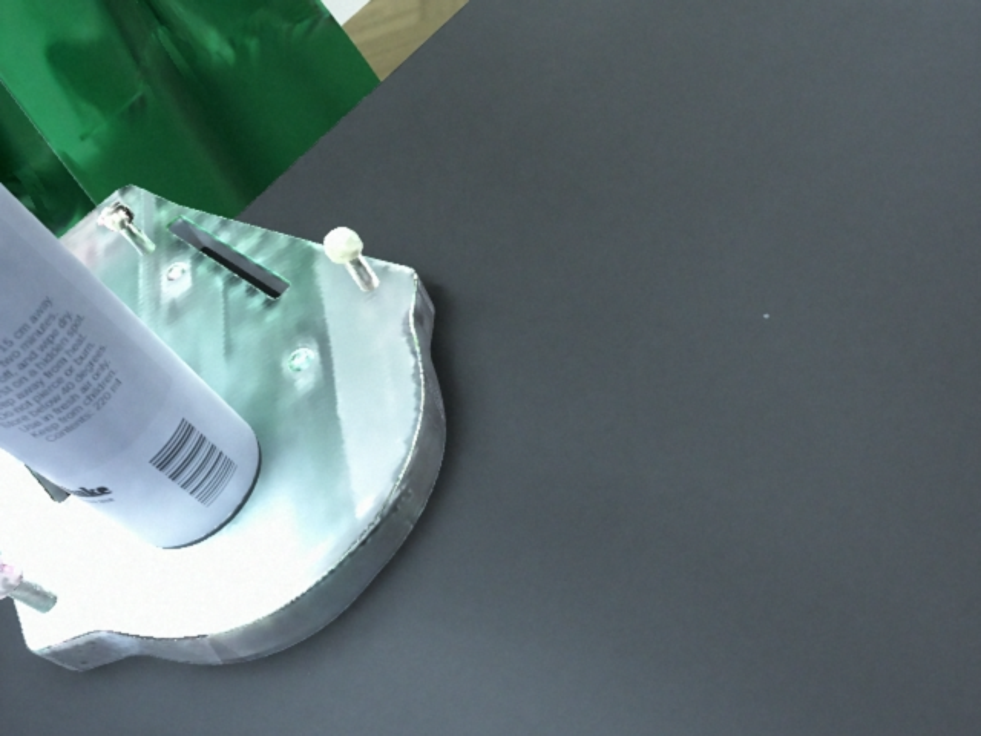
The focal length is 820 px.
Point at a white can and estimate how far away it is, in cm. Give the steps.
Location: (154, 451)
Edges: (13, 456), (143, 323)
Span in pixels = √((143 − 13)² + (456 − 323)²) = 186 px
Real span ≈ 5.0 cm
Depth = focal length × real span ÷ span in pixels = 820 × 5.0 ÷ 186 = 22.0 cm
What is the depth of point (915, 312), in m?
0.262
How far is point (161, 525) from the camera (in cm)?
25.9
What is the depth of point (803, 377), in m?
0.261
